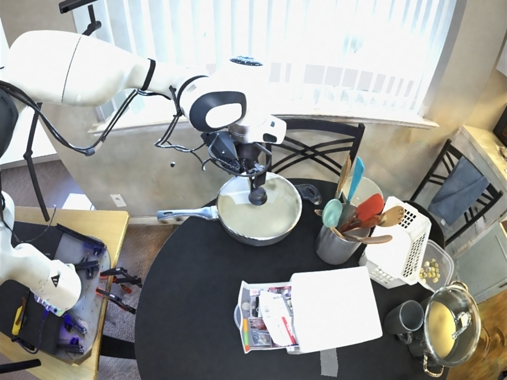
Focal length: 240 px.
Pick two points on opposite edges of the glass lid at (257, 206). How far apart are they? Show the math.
Physical span ≈ 27.1 cm
Edge pixels: (216, 212), (301, 200)
Apparent span = √((301 − 216)² + (212 − 200)²) = 86 px
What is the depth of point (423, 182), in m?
1.16
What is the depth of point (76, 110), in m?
0.87
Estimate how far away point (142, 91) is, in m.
0.40
